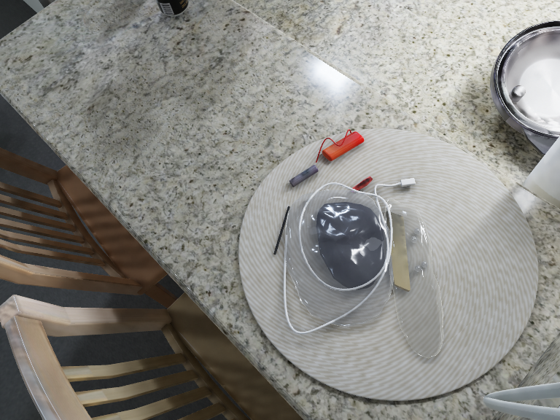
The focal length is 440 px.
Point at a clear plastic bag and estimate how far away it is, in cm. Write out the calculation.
Position in the image: (330, 270)
Edges: (333, 190), (343, 327)
Apparent size = √((343 - 333)² + (327 - 190)²) = 137 px
Actual size ≈ 21.7 cm
Depth = focal length · actual size / apparent size = 440 · 21.7 / 137 = 69.7 cm
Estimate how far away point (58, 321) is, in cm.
70.2
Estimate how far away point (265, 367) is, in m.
0.639
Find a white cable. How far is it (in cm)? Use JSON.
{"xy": [406, 183], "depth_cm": 71.5}
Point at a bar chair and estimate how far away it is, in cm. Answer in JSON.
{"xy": [123, 251], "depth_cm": 111.9}
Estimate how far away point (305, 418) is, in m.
0.609
